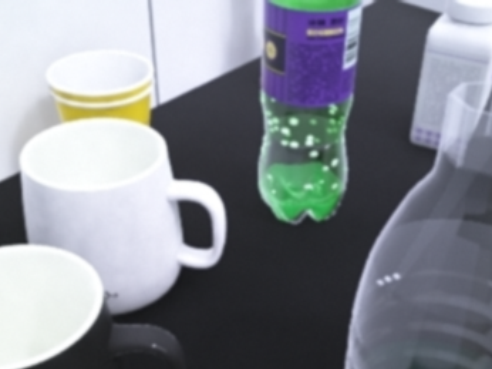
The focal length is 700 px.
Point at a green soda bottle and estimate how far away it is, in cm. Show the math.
Location: (302, 52)
Edge pixels: (263, 109), (348, 111)
Apparent size = √((348 - 263)² + (111 - 109)²) = 85 px
Physical size ≈ 5.6 cm
Distance from the camera = focal length × physical size / apparent size = 700 × 5.6 / 85 = 46.1 cm
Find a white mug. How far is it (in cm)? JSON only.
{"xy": [78, 198], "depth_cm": 37.2}
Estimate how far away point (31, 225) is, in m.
0.398
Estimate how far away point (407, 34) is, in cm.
81.8
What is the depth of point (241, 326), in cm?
42.7
